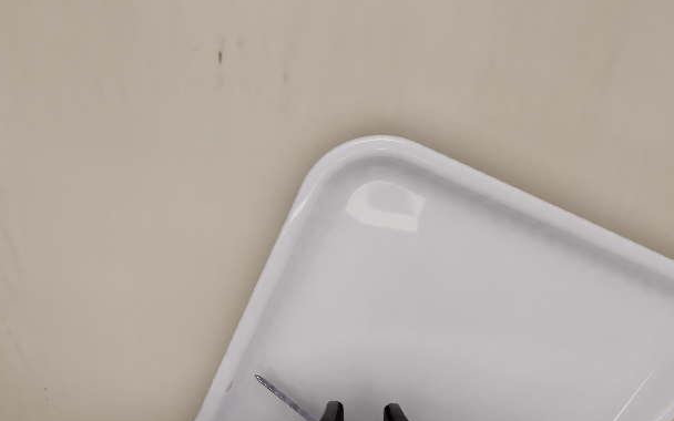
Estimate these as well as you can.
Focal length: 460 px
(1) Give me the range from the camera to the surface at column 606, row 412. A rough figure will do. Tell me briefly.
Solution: Looks like 22 centimeters.
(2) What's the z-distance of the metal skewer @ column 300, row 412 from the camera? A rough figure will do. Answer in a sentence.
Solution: That's 21 centimeters.
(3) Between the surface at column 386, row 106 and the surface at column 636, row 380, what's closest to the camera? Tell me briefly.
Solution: Should be the surface at column 386, row 106.
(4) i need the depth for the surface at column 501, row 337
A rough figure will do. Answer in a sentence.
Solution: It's 20 centimeters away.
